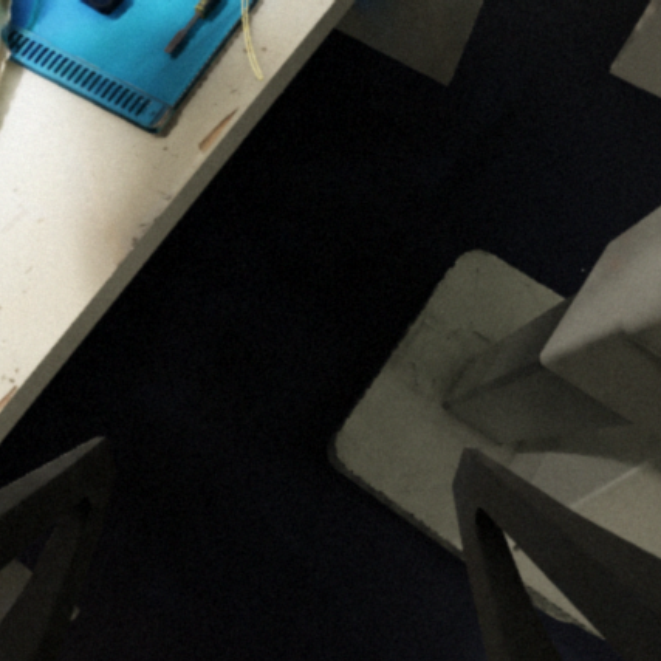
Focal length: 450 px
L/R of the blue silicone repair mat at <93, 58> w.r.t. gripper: Left
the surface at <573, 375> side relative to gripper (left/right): Right
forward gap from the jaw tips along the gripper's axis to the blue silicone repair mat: 335 mm
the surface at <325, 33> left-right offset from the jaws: Right: 20 mm
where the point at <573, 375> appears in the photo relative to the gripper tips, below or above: Above
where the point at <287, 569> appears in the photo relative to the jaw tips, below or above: Below
